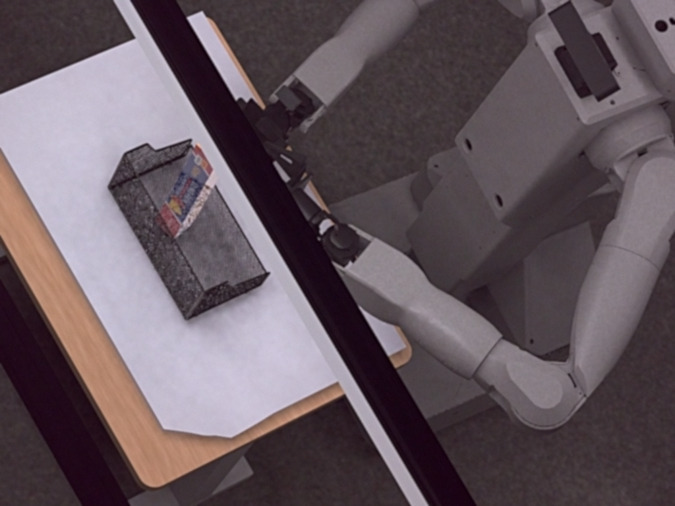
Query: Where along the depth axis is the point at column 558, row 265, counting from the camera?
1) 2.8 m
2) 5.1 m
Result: 2)
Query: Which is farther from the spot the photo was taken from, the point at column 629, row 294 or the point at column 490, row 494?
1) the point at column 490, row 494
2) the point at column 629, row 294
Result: 1)
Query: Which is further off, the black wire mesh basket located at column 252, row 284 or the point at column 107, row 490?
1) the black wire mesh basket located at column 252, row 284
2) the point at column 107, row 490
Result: 1)
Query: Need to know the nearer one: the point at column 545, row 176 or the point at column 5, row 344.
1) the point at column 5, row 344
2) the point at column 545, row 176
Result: 1)
